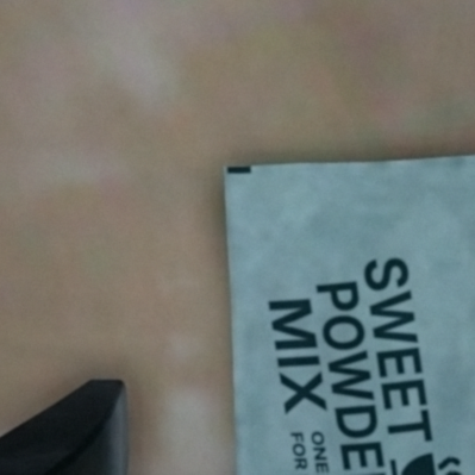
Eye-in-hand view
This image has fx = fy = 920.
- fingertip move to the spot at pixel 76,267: 3.5 centimetres left; 1.3 centimetres up; 1.4 centimetres forward
